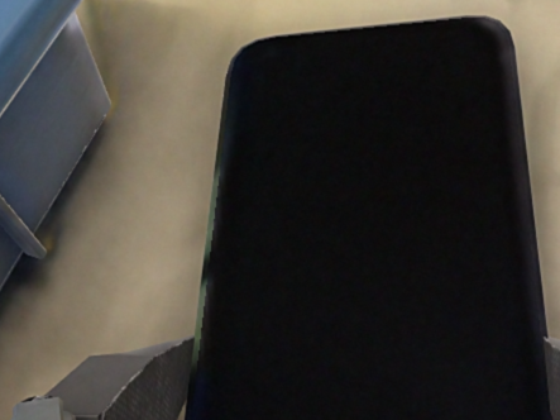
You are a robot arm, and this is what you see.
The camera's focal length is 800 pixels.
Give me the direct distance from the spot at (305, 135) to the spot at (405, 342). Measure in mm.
58mm
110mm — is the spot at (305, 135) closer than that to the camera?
no
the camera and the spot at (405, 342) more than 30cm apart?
no
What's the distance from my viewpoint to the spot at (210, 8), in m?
0.250m
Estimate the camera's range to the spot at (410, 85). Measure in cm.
20.4cm
